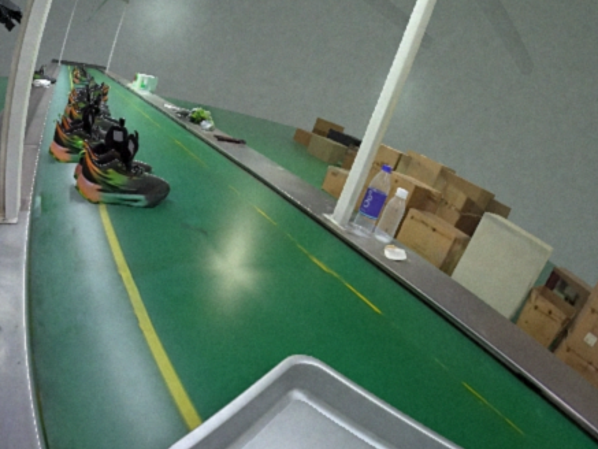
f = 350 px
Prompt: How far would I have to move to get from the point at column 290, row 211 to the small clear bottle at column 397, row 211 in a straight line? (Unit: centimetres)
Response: 33.7

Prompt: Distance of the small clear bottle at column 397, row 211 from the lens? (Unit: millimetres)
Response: 1044

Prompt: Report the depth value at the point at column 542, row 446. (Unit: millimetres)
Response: 414

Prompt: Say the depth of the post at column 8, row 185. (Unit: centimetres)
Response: 45.5

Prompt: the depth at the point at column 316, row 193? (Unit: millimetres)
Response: 1364

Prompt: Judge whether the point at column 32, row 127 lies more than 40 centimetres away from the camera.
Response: Yes

